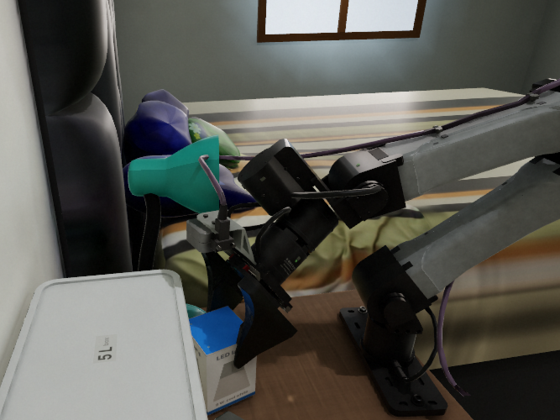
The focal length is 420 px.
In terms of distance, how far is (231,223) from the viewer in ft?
1.480

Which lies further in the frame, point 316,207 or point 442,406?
point 442,406

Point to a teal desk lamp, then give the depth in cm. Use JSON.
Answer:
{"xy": [150, 244], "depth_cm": 53.7}

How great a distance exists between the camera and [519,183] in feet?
1.774

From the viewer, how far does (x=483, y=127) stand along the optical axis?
0.492 meters

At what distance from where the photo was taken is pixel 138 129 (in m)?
0.986

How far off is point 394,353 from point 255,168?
311 millimetres

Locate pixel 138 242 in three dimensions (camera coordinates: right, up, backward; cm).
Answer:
(-45.6, -10.3, -127.8)

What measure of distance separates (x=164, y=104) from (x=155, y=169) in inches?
30.62

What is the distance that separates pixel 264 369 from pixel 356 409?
12.3cm

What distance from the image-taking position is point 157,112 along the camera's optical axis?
3.633ft

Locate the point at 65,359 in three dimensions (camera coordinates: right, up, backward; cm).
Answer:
(-19.1, -13.4, -34.2)

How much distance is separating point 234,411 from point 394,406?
0.191 meters

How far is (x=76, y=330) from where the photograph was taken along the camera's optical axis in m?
0.377

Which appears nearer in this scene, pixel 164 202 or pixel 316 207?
pixel 316 207

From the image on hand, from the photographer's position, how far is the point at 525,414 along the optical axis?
1.149m

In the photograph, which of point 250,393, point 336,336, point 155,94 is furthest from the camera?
point 155,94

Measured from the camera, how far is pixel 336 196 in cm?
44.2
